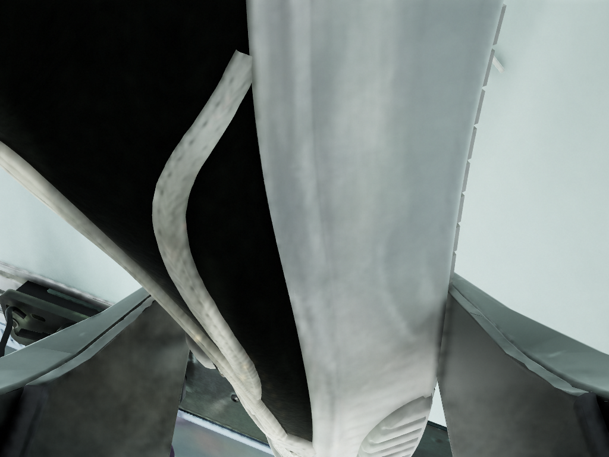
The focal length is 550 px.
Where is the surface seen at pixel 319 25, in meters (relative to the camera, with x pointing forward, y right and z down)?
(0.073, 0.002, -0.027)

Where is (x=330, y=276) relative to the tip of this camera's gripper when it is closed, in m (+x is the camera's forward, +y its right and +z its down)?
(-0.041, 0.004, 0.000)

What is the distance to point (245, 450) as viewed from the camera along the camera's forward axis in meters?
0.579

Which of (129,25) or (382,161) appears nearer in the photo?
(129,25)

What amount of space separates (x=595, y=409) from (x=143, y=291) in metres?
0.092

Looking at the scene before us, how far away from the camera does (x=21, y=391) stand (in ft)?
0.236

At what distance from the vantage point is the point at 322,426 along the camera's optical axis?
5.02 inches

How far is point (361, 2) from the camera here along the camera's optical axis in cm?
7.3

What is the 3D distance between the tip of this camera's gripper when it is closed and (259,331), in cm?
4.0

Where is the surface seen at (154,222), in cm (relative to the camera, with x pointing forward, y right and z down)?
(8.6, -2.4, -0.1)

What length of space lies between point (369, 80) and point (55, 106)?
0.149ft

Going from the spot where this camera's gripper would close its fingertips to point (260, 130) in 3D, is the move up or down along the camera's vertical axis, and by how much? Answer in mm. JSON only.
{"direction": "up", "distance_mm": 24}

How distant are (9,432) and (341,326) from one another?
0.060m

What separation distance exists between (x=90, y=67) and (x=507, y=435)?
3.28 inches

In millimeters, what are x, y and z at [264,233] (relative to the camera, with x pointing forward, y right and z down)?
(93, -7, 1)

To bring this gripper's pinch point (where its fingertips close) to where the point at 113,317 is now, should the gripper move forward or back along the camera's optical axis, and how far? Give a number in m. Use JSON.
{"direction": "back", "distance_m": 0.037}

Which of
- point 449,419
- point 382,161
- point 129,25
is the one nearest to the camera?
point 129,25

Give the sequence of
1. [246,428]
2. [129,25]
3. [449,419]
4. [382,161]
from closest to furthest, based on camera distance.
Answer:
[129,25], [382,161], [449,419], [246,428]

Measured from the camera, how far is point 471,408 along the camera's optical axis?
0.353 ft

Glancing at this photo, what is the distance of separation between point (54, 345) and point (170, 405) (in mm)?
44

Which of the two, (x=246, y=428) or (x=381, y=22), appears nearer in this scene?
(x=381, y=22)

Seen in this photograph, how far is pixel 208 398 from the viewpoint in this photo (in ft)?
1.798

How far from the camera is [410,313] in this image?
0.378 ft

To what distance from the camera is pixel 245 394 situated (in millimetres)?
124

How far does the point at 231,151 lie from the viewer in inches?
3.24

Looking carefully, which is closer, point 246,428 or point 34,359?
point 34,359
